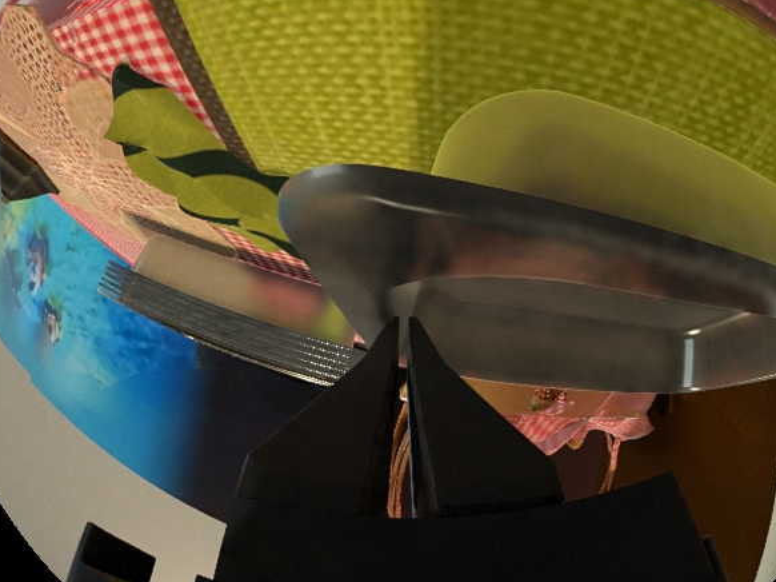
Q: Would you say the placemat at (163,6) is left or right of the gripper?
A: left
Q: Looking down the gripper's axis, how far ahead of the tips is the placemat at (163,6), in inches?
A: 1.1
